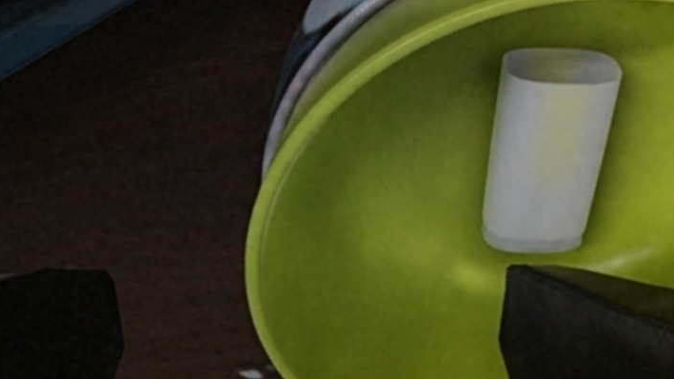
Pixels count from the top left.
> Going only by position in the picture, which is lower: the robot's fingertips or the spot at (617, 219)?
the robot's fingertips
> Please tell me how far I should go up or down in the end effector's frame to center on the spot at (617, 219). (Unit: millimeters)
38 down
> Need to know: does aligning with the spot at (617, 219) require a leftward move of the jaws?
no
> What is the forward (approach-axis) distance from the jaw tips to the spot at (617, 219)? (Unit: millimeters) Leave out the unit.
122
